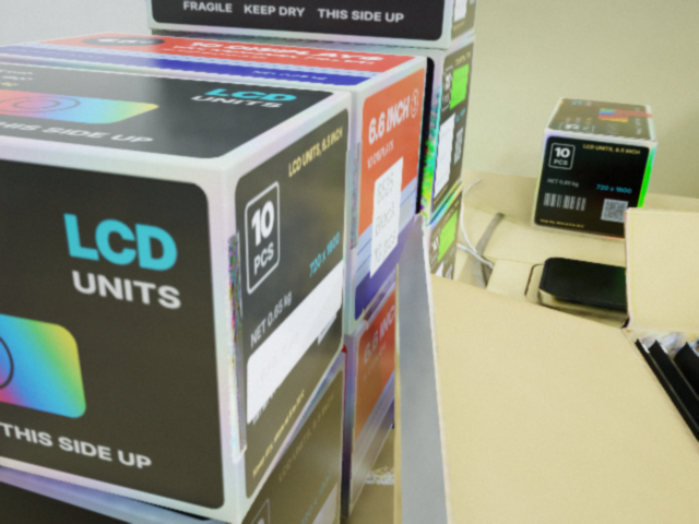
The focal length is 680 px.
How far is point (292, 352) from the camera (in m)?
0.196
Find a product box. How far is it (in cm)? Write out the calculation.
Pixel: (575, 165)
Edge pixels: (539, 159), (650, 175)
Apparent size = √((650 − 539)² + (175 − 159)²) = 112 px
Physical size ≈ 9.5 cm
Depth = focal length × physical size ÷ apparent size = 680 × 9.5 ÷ 112 = 57.7 cm
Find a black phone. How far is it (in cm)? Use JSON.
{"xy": [603, 289], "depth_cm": 50.7}
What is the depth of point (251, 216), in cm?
15.3
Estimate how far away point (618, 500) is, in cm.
16.9
